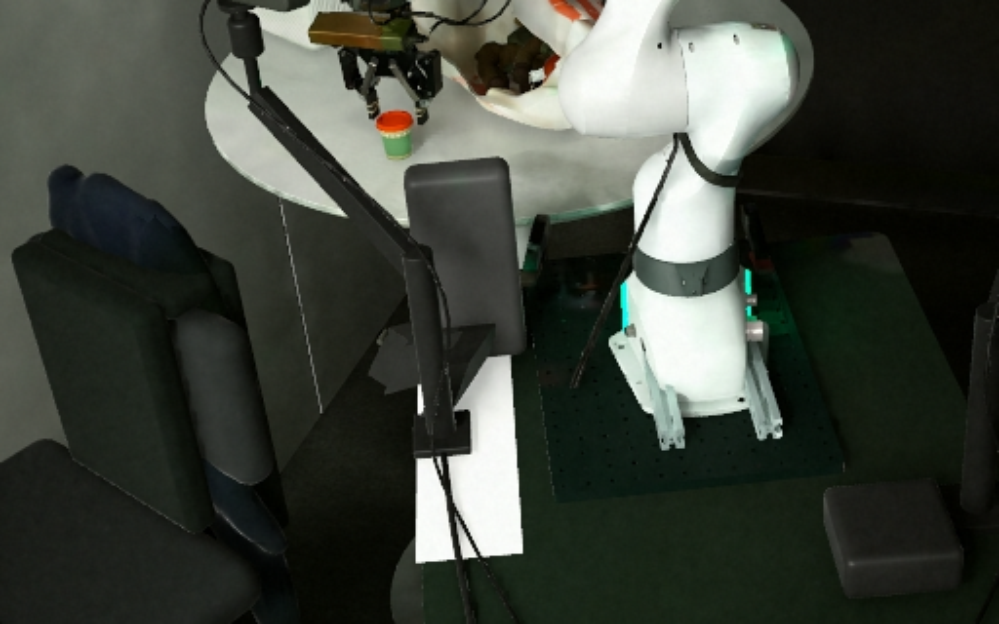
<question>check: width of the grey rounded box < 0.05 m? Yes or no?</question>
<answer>no</answer>
